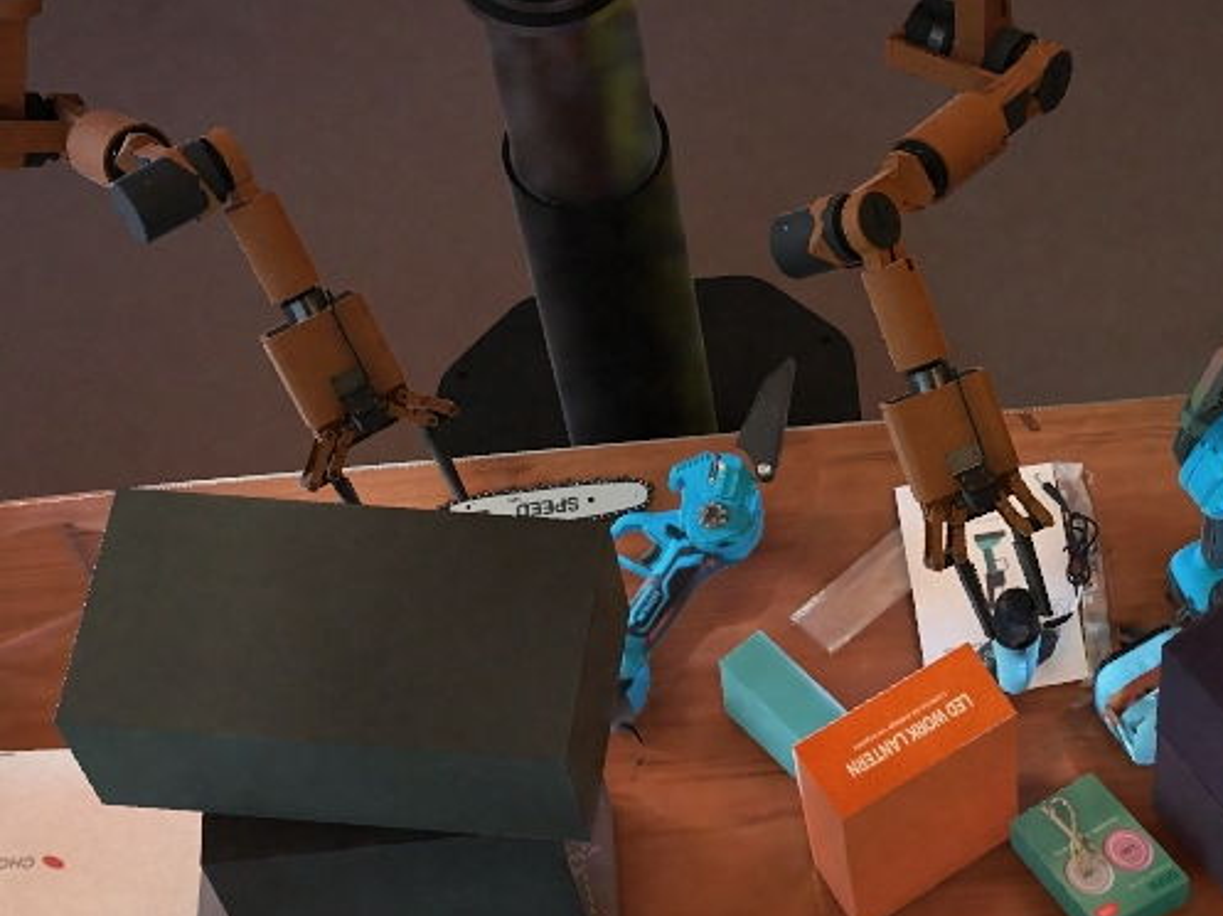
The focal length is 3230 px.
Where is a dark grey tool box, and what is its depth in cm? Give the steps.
Position in the image: (230, 661)
Edge pixels: (74, 641), (617, 683)
Size in pixels = sqrt((617 - 74)^2 + (683 - 641)^2) = 545 px
Real size: about 37.7 cm
Depth = focal length * real size / size in pixels = 3230 * 37.7 / 545 = 223.4 cm
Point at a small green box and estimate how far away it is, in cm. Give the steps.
Position in the image: (1135, 890)
Edge pixels: (1053, 898), (1141, 826)
Size in pixels = sqrt((1141 - 1053)^2 + (898 - 826)^2) = 114 px
Real size: about 9.2 cm
Depth = focal length * real size / size in pixels = 3230 * 9.2 / 114 = 260.7 cm
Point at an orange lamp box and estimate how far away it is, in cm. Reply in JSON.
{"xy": [956, 771], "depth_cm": 248.5}
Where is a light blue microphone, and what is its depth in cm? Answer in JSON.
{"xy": [1017, 636], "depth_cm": 253.1}
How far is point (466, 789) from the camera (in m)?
2.239
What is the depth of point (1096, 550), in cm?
277.8
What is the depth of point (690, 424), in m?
3.353
